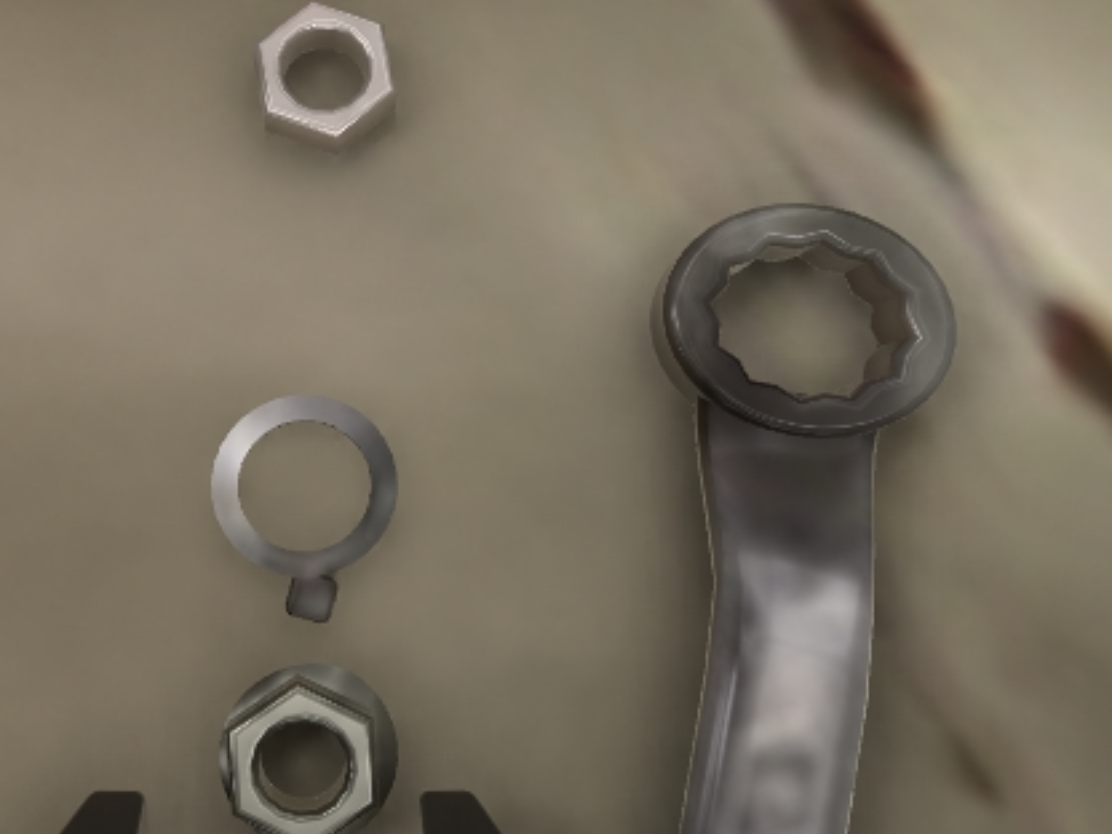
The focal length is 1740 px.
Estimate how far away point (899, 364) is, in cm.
14.2
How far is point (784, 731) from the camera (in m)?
0.13
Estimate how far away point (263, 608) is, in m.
0.15
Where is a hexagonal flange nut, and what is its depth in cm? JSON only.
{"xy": [367, 773], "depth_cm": 14.1}
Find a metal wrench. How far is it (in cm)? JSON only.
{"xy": [755, 453], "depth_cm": 14.1}
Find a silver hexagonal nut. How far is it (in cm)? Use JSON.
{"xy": [380, 84], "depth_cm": 14.9}
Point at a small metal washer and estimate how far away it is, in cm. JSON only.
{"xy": [311, 597], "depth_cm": 14.6}
